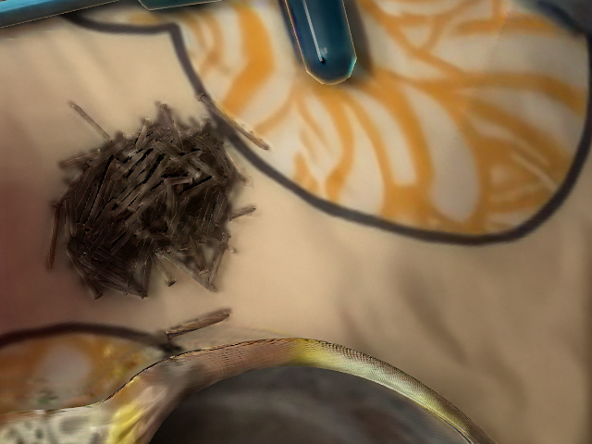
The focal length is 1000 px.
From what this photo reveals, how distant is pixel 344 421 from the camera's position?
1.041ft

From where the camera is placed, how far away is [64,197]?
34.9 cm

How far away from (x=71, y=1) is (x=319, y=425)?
0.172 metres

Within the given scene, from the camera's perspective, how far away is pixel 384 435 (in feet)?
1.034

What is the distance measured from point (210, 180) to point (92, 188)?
0.042 meters

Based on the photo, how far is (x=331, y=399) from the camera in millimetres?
315

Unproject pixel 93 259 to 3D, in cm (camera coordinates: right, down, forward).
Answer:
(-6.9, 1.3, 34.4)

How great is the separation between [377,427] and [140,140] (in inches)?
5.08

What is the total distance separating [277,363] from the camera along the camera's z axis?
0.913 feet

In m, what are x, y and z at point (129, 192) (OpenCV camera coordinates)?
(-0.057, -0.010, 0.344)

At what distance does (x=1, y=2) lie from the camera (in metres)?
0.357

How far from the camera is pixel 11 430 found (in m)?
0.271

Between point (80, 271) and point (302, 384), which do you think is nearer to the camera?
point (302, 384)

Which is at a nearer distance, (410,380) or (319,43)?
(410,380)

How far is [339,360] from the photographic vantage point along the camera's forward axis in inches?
11.30

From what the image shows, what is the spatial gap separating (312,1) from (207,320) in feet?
0.385

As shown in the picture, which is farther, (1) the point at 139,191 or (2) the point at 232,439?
(1) the point at 139,191

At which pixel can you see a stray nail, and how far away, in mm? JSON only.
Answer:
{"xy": [242, 130], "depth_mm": 360}
